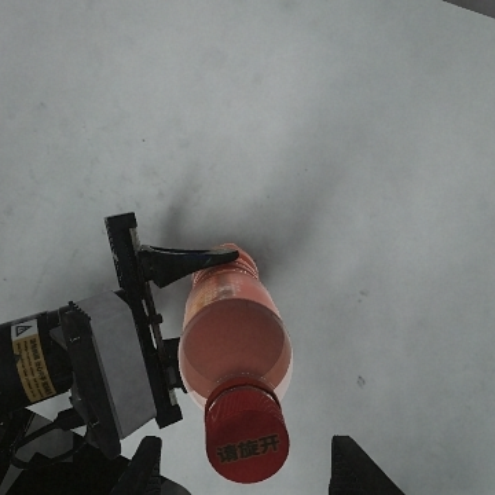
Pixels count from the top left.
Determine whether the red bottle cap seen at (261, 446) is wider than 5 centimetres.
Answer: no
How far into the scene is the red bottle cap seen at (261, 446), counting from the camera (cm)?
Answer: 12.7 centimetres
